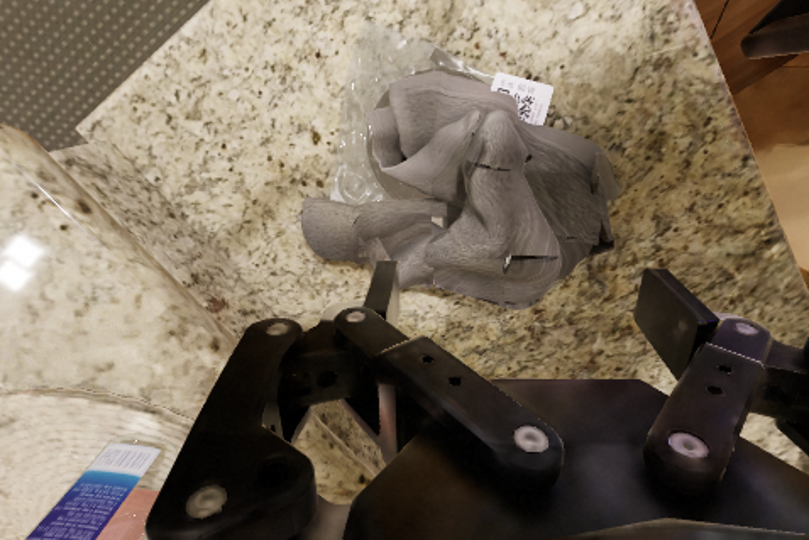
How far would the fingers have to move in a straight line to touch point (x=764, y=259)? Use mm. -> 404 mm.
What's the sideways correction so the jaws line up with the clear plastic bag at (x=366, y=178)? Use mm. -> Left 96 mm.
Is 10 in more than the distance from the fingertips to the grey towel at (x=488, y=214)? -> Yes.
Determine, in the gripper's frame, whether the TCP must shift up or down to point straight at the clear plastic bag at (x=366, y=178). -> Down.
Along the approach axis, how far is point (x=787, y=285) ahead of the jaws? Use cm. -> 25.8 cm.
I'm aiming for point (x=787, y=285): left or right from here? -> Right.
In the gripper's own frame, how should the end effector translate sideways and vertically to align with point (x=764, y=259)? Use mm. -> Right 292 mm / down 104 mm.
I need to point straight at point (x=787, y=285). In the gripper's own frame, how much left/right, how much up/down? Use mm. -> Right 325 mm / down 132 mm.
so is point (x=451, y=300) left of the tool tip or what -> Yes.
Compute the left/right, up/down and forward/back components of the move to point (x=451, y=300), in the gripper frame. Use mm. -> Left 18 mm / down 154 mm / forward 257 mm.
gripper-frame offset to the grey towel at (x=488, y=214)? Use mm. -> Right 5 mm / down 24 mm / forward 148 mm.
